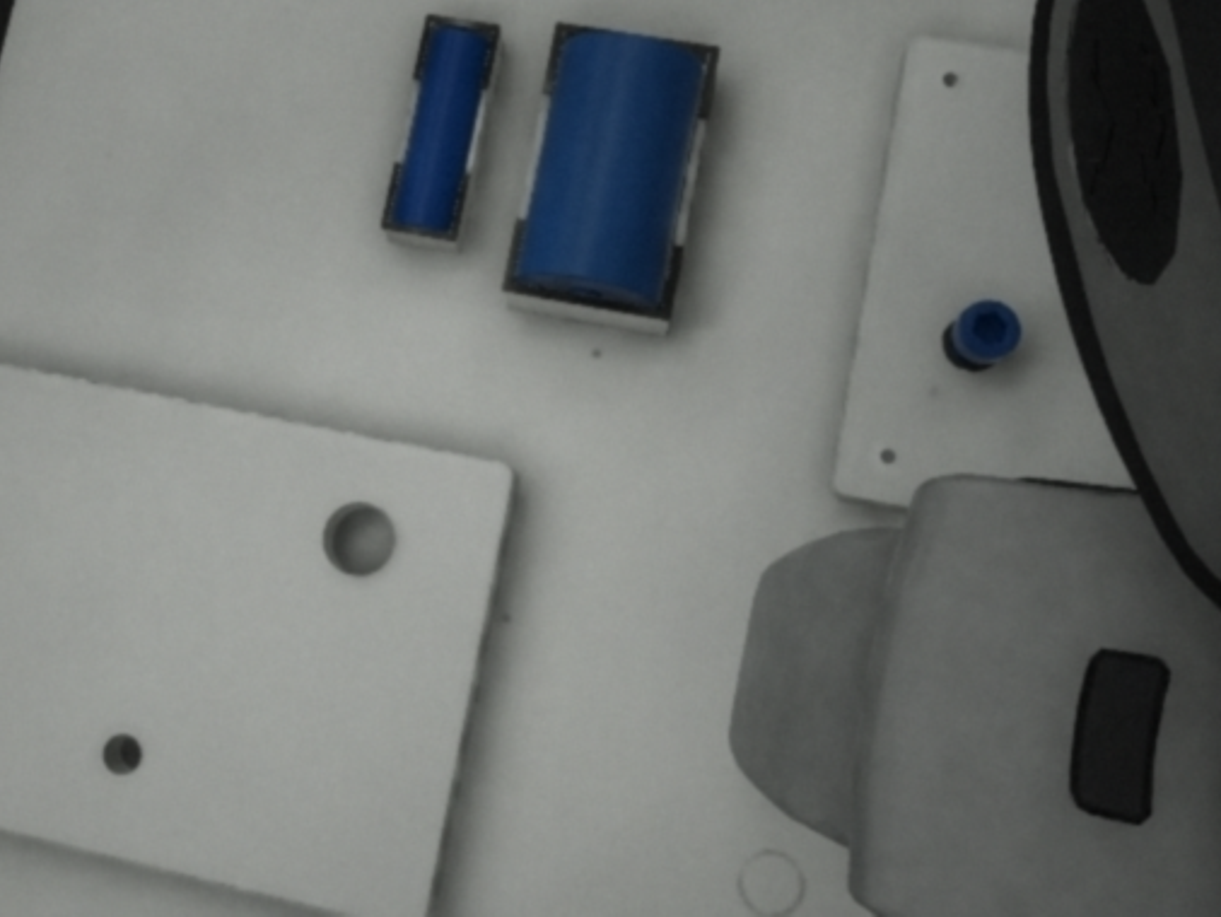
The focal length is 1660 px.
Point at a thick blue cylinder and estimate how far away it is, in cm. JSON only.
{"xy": [626, 109], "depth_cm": 37.1}
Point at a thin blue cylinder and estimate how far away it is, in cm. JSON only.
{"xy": [457, 49], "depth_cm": 39.8}
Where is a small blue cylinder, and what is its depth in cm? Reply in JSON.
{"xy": [988, 339], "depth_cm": 36.2}
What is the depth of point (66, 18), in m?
0.430
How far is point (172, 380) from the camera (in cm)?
40.9
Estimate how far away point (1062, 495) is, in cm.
22.7
